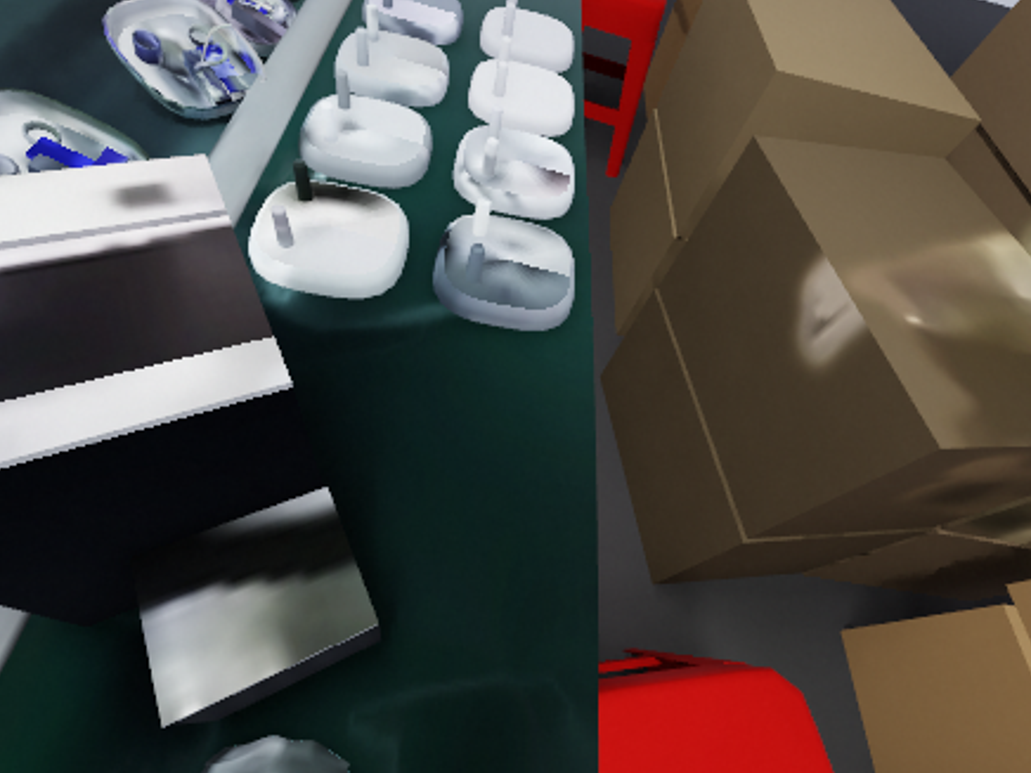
The physical width of the white shell at x=329, y=223 comes out to 112mm.
The distance from the camera to the white shell at x=329, y=223 comes out to 364mm.
From where the picture was taken, the black box-shaped machine is about 138mm away.
